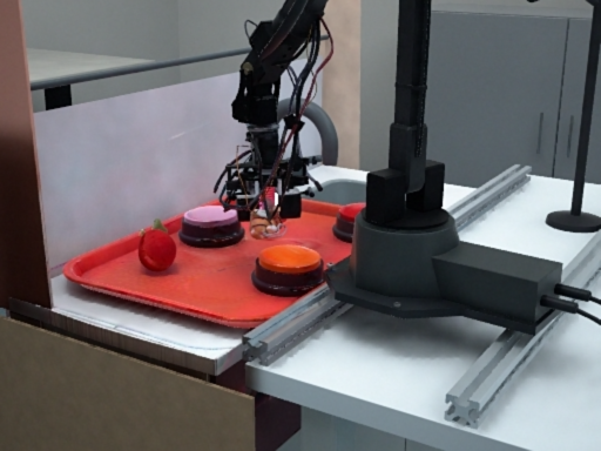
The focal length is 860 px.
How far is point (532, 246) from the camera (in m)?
1.11
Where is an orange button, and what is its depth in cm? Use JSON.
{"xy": [274, 263], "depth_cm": 94.9}
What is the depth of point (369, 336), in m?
0.85
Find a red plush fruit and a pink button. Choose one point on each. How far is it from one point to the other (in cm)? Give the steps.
Red plush fruit: pixel (164, 248), depth ≈ 100.4 cm
Pink button: pixel (197, 228), depth ≈ 109.6 cm
Gap in the image plane ≈ 3.6 cm
Depth gap = 109.6 - 100.4 = 9.2 cm
Straight-line distance = √(gap in the image plane² + depth gap²) = √(3.6² + 9.2²) = 9.9 cm
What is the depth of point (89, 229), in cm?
107.0
